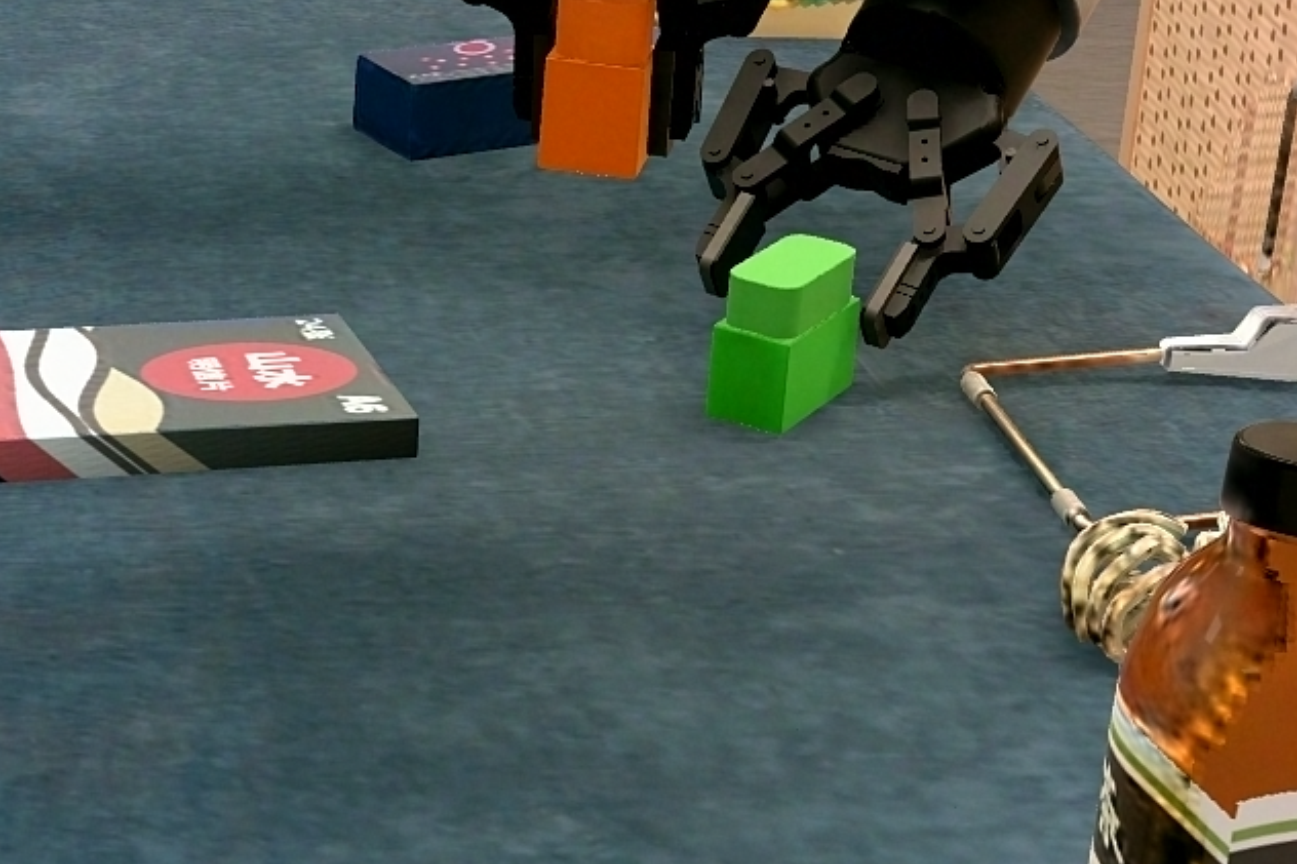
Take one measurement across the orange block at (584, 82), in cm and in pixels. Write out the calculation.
Physical span ≈ 3.3 cm
Edge pixels: (544, 80), (650, 86)
Span in the image = √((650 - 544)² + (86 - 80)²) = 106 px
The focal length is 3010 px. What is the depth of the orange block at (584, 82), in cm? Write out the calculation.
Depth = focal length × physical span / span in the image = 3010 × 3.3 / 106 = 93.7 cm
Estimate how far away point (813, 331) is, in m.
1.10
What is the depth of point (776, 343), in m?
1.09
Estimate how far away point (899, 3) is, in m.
1.17
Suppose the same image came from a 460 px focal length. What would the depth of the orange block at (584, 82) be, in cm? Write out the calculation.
Depth = focal length × physical span / span in the image = 460 × 3.3 / 106 = 14.3 cm
